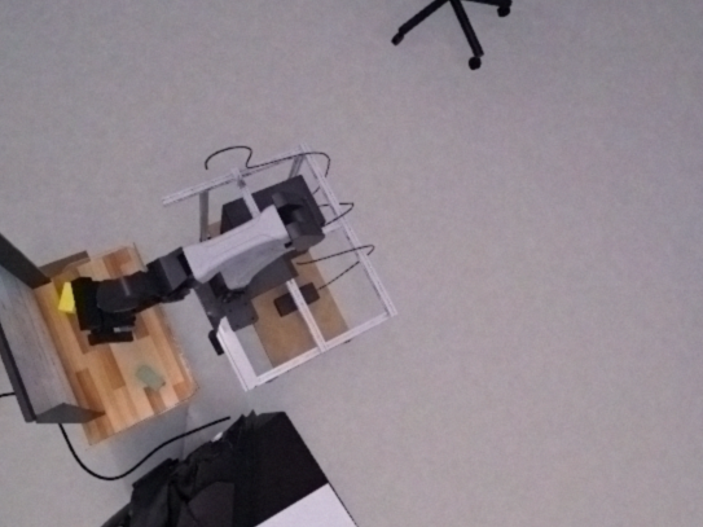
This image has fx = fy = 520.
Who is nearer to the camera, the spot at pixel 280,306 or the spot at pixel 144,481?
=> the spot at pixel 144,481
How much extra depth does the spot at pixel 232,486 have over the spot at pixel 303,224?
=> 21.9 centimeters
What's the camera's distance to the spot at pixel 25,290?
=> 108.4 centimeters
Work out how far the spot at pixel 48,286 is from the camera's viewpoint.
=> 116.8 centimeters
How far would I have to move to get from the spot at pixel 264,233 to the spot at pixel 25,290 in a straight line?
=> 59.5 centimeters
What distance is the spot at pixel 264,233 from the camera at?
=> 90.4 centimeters
